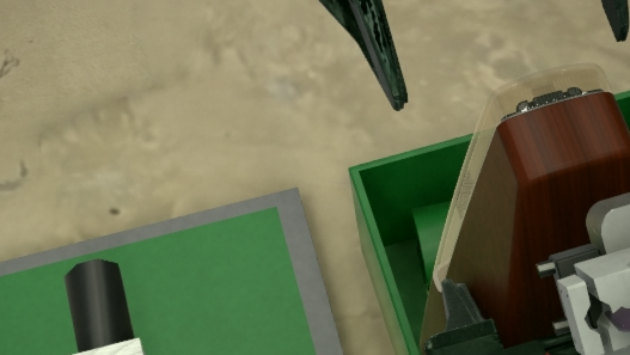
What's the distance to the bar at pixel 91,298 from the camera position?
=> roughly 761 millimeters
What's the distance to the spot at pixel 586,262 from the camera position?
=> roughly 576 millimeters
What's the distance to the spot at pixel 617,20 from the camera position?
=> roughly 724 millimeters
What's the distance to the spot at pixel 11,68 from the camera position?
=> roughly 1086 millimeters
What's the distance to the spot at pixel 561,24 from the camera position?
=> roughly 1066 millimeters
